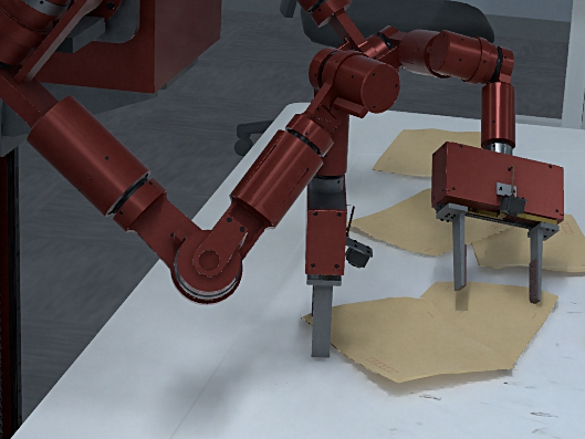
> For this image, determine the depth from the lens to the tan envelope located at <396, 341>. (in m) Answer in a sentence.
Along the camera's viewing axis, the tan envelope located at <396, 341> is 2.03 meters out.
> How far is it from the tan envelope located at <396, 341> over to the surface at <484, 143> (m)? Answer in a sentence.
Measured point to point, the tan envelope located at <396, 341> and the surface at <484, 143> are 0.33 meters apart.
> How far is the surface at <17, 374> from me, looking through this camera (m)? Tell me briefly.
The surface at <17, 374> is at a depth of 2.45 meters.
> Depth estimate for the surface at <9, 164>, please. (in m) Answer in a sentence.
From the viewpoint of this photo, the surface at <9, 164> is 2.36 meters away.
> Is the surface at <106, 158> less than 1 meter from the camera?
No
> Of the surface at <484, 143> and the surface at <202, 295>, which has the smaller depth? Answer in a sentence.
Between the surface at <202, 295> and the surface at <484, 143>, the nearer to the camera turns out to be the surface at <202, 295>.
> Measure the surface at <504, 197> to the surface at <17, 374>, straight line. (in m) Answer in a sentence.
From the surface at <504, 197> to the surface at <17, 374> it is 0.74 meters.
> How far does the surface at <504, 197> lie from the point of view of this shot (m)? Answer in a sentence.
The estimated depth of the surface at <504, 197> from the camera is 2.15 meters.
